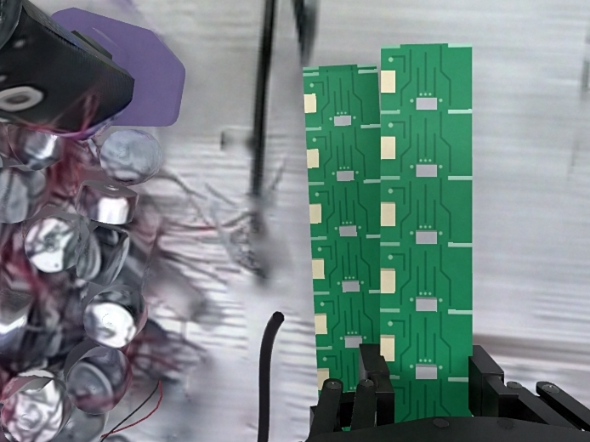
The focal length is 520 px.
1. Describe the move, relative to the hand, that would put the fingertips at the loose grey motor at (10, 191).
162 mm left, 58 mm up and 35 mm forward to reach the loose grey motor at (10, 191).
